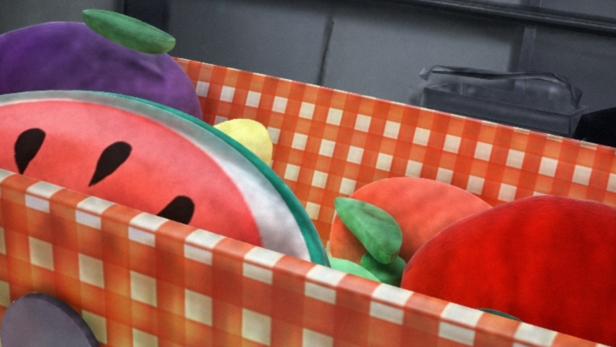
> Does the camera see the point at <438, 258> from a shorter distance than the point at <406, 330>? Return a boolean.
False
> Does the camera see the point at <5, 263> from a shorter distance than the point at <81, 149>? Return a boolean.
True
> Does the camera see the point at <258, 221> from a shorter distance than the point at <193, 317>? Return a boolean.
False
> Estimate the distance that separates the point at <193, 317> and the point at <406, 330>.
About 3.7 cm
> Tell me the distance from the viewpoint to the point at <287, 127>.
About 33.1 cm
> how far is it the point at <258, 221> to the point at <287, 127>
About 15.7 cm
